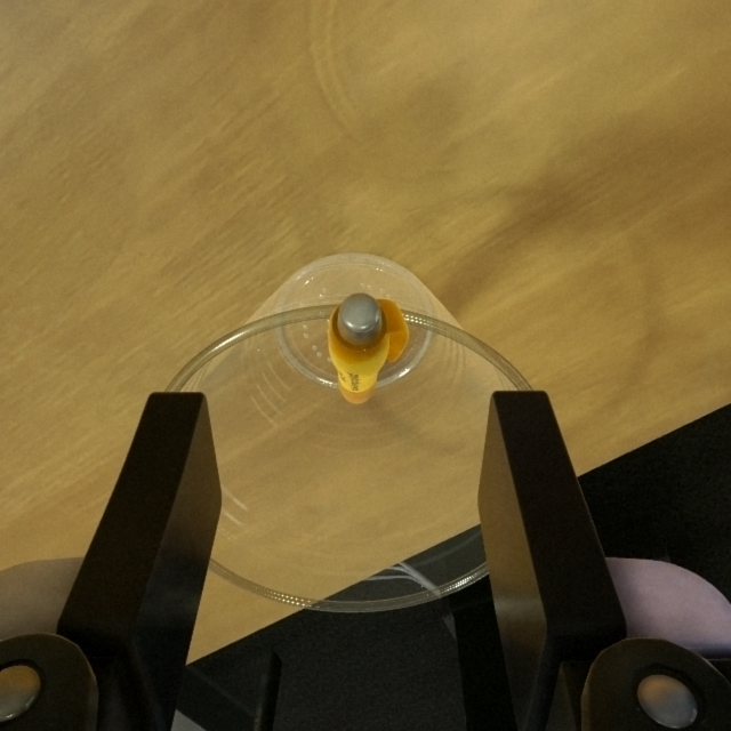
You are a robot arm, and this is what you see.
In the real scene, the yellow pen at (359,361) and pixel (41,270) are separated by 14 centimetres, point to point.
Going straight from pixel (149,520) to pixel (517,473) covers 4 centimetres.
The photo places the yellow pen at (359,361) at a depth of 12 centimetres.
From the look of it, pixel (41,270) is 22 centimetres from the camera.
